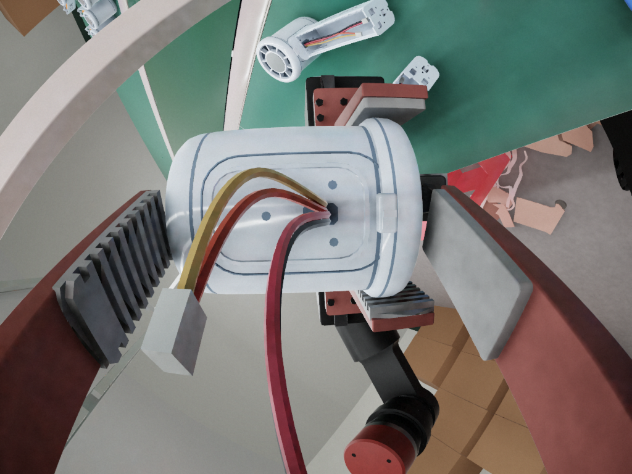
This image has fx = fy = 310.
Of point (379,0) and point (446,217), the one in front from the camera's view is point (446,217).
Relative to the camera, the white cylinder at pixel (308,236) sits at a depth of 7.2 centimeters.
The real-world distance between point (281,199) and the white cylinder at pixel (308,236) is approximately 1.1 centimeters.
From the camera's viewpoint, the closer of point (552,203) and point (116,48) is point (116,48).
